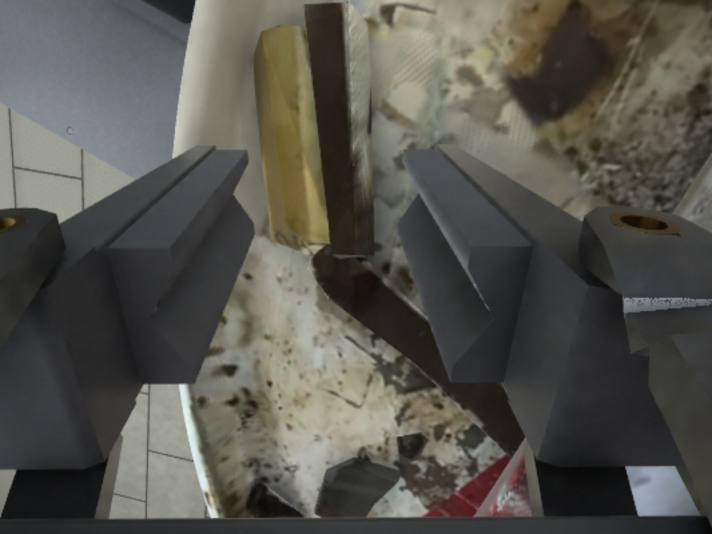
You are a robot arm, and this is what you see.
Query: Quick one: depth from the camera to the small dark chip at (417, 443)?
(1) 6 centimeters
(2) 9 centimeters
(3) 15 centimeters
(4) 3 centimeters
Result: 3
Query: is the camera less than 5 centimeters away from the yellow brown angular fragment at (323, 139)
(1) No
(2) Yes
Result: 1
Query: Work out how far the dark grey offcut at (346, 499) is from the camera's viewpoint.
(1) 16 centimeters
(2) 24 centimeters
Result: 1
